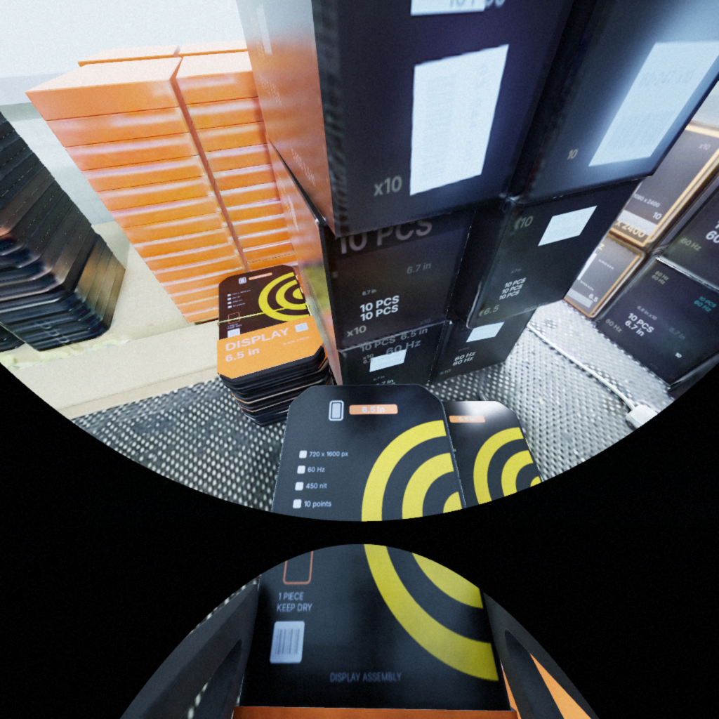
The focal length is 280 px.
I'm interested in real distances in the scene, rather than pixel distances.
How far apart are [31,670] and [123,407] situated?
36.3cm

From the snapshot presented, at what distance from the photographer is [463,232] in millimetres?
164

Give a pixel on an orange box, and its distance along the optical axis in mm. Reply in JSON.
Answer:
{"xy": [234, 137], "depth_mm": 248}

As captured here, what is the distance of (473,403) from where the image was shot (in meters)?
0.222

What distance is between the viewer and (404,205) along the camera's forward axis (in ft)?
0.402

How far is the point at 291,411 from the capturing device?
153 millimetres

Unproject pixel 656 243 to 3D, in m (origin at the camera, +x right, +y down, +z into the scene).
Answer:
(0.276, -0.108, 0.261)

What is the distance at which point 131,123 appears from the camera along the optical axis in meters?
0.217

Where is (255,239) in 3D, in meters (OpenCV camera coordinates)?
(-0.118, -0.137, 0.318)

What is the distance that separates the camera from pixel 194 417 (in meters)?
0.279

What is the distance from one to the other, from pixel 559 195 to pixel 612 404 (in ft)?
0.765

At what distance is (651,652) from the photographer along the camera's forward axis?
11mm

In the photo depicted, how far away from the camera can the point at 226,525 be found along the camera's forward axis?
16mm

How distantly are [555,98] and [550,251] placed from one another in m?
0.087

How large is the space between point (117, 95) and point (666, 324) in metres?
0.502

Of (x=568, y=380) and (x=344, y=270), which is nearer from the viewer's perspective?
(x=344, y=270)

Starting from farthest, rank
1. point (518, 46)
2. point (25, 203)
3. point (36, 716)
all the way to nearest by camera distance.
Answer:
point (25, 203)
point (518, 46)
point (36, 716)

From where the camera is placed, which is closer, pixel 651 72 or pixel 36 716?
pixel 36 716
